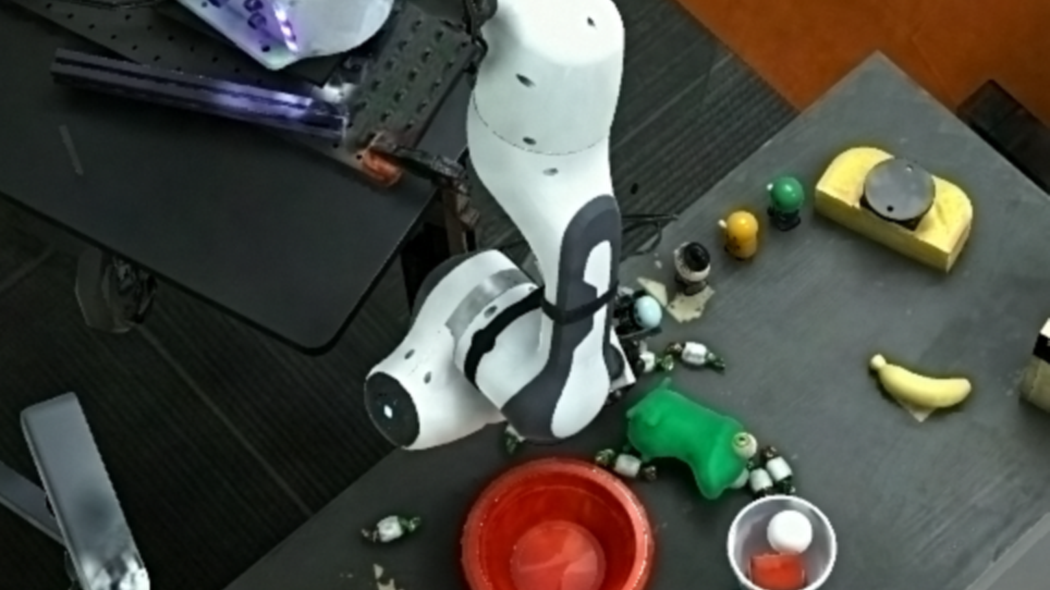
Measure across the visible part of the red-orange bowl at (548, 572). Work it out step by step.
True size ≈ 17.7 cm
Opposite edges: (460, 550), (652, 550)
Size in the image = 652 − 460 = 192 px
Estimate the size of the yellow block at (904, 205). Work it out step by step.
True size ≈ 15.1 cm
Opposite edges: (828, 167), (966, 236)
Size in the image = √((966 − 828)² + (236 − 167)²) = 154 px
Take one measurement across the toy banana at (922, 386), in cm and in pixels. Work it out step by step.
True size ≈ 8.3 cm
Opposite edges: (878, 374), (962, 398)
Size in the image = √((962 − 878)² + (398 − 374)²) = 87 px
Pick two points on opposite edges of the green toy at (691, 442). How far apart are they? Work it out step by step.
True size ≈ 12.7 cm
Opposite edges: (634, 406), (746, 478)
Size in the image = √((746 − 634)² + (478 − 406)²) = 133 px
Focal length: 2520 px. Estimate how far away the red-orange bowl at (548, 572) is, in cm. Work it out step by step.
Distance from the camera = focal length × true size ÷ size in the image = 2520 × 17.7 ÷ 192 = 232.3 cm
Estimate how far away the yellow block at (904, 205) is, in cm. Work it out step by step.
Distance from the camera = focal length × true size ÷ size in the image = 2520 × 15.1 ÷ 154 = 247.1 cm
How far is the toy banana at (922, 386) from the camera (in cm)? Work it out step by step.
Distance from the camera = focal length × true size ÷ size in the image = 2520 × 8.3 ÷ 87 = 240.4 cm
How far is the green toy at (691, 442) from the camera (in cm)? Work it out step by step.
Distance from the camera = focal length × true size ÷ size in the image = 2520 × 12.7 ÷ 133 = 240.6 cm
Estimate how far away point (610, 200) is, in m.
1.97
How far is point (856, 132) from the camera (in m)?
2.57
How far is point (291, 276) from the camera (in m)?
2.33
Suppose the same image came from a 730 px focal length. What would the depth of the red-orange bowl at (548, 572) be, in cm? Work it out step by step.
Distance from the camera = focal length × true size ÷ size in the image = 730 × 17.7 ÷ 192 = 67.3 cm
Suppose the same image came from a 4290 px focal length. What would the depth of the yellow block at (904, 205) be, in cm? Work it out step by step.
Distance from the camera = focal length × true size ÷ size in the image = 4290 × 15.1 ÷ 154 = 420.6 cm
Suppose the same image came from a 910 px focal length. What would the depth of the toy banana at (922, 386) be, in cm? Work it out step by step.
Distance from the camera = focal length × true size ÷ size in the image = 910 × 8.3 ÷ 87 = 86.8 cm
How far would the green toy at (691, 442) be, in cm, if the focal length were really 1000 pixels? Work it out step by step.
Distance from the camera = focal length × true size ÷ size in the image = 1000 × 12.7 ÷ 133 = 95.5 cm
